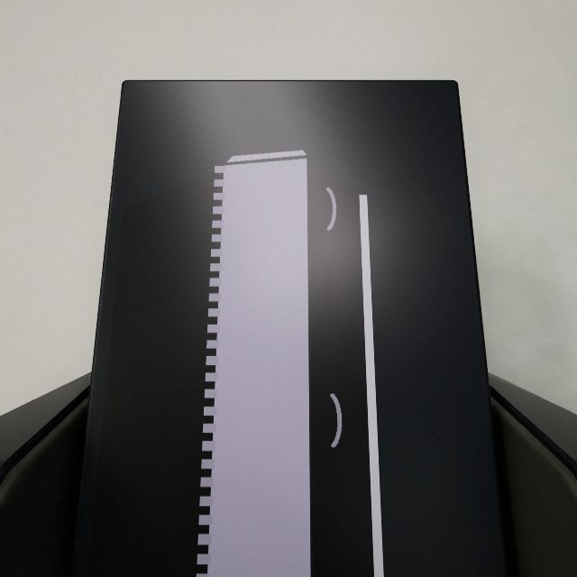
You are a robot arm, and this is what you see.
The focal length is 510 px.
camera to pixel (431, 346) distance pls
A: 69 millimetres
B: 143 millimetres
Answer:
A
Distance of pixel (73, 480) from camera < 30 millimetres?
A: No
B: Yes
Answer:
A
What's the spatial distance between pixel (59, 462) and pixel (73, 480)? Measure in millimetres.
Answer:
6 millimetres
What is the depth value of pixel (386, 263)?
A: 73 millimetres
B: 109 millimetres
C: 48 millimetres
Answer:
A
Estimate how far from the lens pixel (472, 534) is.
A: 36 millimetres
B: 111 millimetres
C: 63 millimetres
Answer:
C
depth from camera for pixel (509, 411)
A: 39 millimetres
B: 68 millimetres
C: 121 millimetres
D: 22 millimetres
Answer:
B
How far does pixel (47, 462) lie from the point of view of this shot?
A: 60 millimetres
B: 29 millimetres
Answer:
A
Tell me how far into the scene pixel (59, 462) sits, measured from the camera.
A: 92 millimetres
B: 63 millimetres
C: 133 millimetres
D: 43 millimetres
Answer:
B
